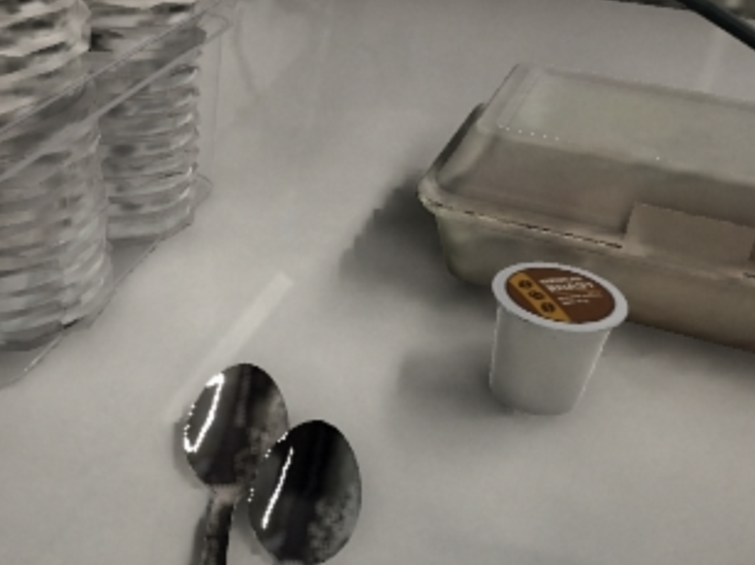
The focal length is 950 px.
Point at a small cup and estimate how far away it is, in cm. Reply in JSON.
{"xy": [534, 377], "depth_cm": 35.8}
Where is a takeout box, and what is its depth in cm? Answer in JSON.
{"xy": [628, 178], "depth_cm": 39.3}
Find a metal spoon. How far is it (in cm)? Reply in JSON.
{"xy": [249, 401], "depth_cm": 34.8}
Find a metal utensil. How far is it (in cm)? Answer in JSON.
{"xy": [291, 490], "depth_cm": 31.8}
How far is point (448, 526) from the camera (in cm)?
31.7
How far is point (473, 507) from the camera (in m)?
0.33
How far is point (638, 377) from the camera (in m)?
0.40
